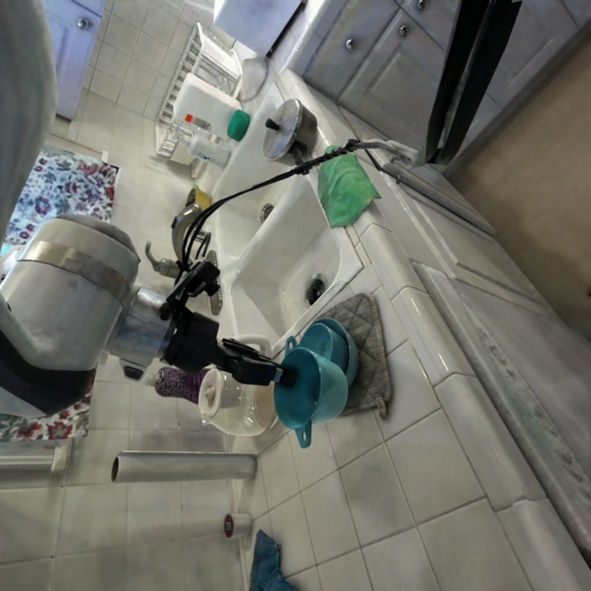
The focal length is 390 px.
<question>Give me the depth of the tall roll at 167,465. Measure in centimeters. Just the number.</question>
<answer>72.5</answer>
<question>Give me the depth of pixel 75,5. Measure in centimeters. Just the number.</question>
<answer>120.3</answer>
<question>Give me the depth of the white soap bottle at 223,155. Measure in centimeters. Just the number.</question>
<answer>137.9</answer>
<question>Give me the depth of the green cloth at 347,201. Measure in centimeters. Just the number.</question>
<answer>75.9</answer>
